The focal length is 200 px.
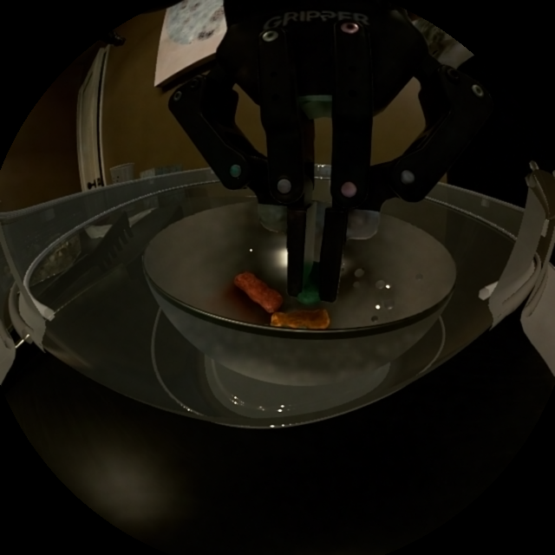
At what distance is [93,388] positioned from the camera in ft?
0.218

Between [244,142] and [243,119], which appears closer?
[244,142]

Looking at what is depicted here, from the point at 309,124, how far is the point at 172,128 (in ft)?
2.805

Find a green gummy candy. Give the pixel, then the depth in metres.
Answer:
(305,296), 0.080 metres

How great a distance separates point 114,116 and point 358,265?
1500 millimetres

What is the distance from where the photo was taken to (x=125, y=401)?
0.218 feet

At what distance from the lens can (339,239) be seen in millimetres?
66

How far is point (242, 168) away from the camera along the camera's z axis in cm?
6.4

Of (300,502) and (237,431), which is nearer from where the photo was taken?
(300,502)

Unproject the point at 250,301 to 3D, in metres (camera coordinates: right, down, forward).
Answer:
(-0.016, 0.014, 0.121)

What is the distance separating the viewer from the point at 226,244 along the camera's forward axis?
12.5 cm

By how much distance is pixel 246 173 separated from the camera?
0.064 metres

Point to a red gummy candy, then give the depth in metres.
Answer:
(253, 290), 0.113 metres

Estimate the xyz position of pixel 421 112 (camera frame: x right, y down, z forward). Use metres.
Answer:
(0.337, -0.388, 0.283)

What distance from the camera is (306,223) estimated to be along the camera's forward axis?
0.068 meters

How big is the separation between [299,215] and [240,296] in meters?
0.068

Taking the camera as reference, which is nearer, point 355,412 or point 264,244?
point 355,412

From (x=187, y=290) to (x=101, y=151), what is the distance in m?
1.633

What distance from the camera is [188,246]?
10.0 cm
